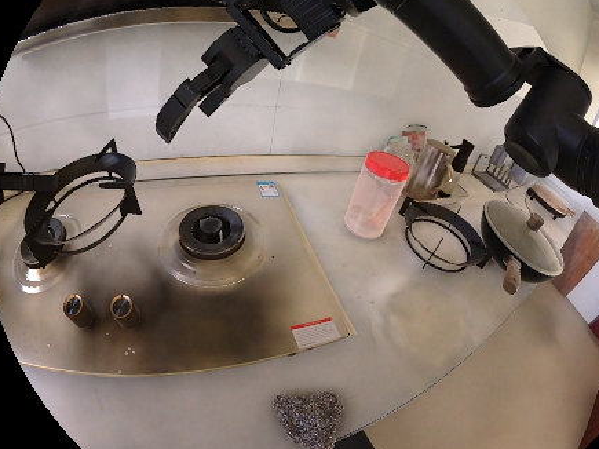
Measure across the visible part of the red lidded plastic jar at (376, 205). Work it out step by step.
Real size ≈ 9.5 cm
Endpoints: (352, 195), (392, 213)
Apparent size = √((392 - 352)² + (213 - 195)²) = 44 px
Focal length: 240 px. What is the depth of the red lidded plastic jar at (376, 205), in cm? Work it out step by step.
Depth = focal length × real size / apparent size = 240 × 9.5 / 44 = 51.8 cm
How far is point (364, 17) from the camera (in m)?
0.513
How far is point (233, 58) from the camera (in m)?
0.218
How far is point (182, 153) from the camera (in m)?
0.540
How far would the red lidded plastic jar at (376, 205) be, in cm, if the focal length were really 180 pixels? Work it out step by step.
Depth = focal length × real size / apparent size = 180 × 9.5 / 44 = 38.9 cm
